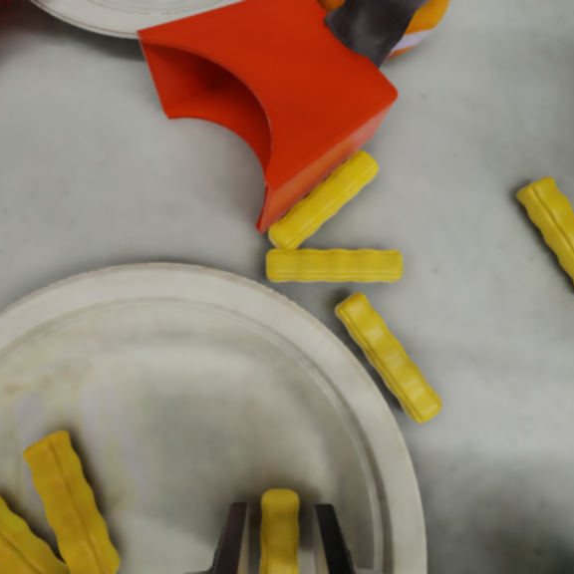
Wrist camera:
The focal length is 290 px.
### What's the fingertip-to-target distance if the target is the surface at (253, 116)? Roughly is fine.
About 17 cm.

